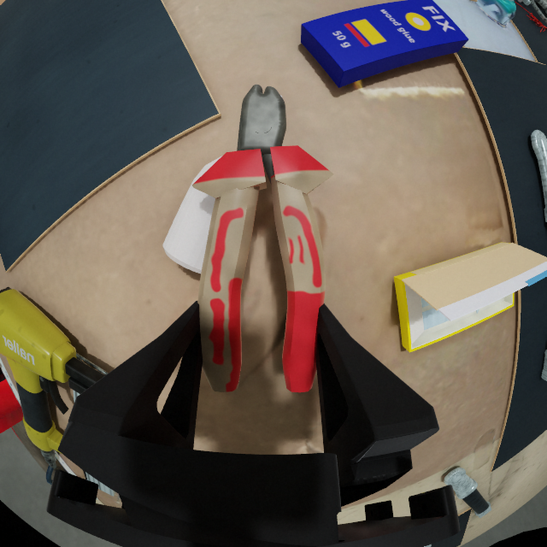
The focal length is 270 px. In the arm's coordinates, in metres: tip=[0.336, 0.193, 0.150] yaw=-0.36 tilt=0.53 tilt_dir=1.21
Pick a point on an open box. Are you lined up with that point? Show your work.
Open box: pixel (453, 281)
Where the gripper would land: (263, 287)
Gap right in the image ≈ 0.119 m
Gap up in the image ≈ 0.010 m
Image right, in the arm's axes = (cos(yaw), sin(yaw)) = (cos(-0.36), sin(-0.36)) = (0.936, -0.352)
Image up, in the arm's axes = (-sin(yaw), cos(yaw)) = (0.352, 0.936)
Move = gap right · image right + gap up · image up = 0.119 · (0.936, -0.352) + 0.010 · (0.352, 0.936) = (0.115, -0.033) m
Target = tip + move = (0.336, 0.193) + (0.115, -0.033) = (0.451, 0.160) m
Distance to move = √(0.115² + (-0.033)²) = 0.120 m
Lined up (within 0.02 m)? 0.120 ≥ 0.02, so no
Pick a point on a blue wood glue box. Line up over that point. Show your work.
Blue wood glue box: pixel (428, 35)
Where the gripper would land: (263, 287)
Gap right in the image ≈ 0.124 m
Gap up in the image ≈ 0.194 m
Image right, in the arm's axes = (cos(yaw), sin(yaw)) = (cos(-0.36), sin(-0.36)) = (0.936, -0.352)
Image up, in the arm's axes = (-sin(yaw), cos(yaw)) = (0.352, 0.936)
Move = gap right · image right + gap up · image up = 0.124 · (0.936, -0.352) + 0.194 · (0.352, 0.936) = (0.184, 0.138) m
Target = tip + move = (0.336, 0.193) + (0.184, 0.138) = (0.520, 0.331) m
Distance to move = √(0.184² + 0.138²) = 0.230 m
Lined up already (within 0.02 m)? 0.230 ≥ 0.02, so no
